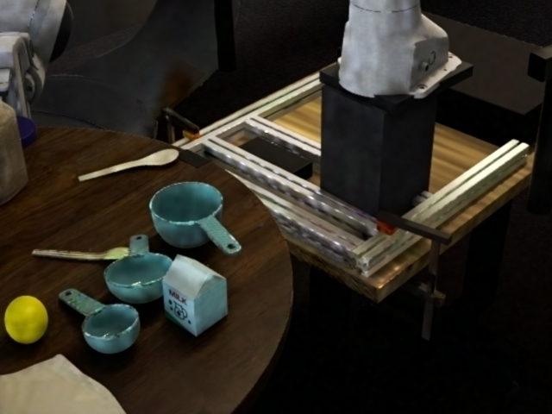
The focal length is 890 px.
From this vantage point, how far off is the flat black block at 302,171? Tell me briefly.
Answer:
5.5 ft or so.
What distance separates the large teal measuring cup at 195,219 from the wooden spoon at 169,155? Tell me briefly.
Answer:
approx 0.6 ft
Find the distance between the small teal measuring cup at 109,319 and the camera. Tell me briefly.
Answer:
3.3 ft.
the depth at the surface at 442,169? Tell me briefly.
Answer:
Estimated at 5.7 ft.
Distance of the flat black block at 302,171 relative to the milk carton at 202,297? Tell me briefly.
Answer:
I'd say 2.5 ft.
